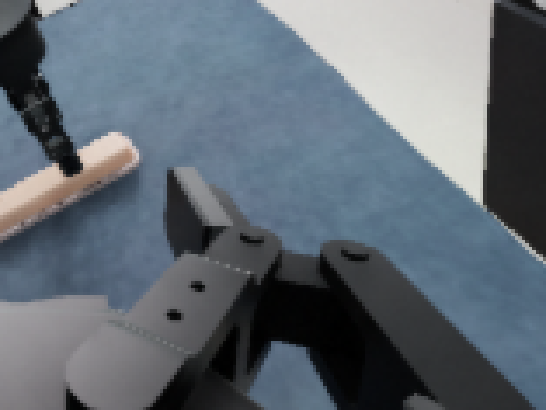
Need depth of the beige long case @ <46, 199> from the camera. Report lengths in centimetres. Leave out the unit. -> 53.6
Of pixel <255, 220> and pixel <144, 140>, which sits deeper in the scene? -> pixel <144, 140>
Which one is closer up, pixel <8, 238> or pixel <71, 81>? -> pixel <8, 238>
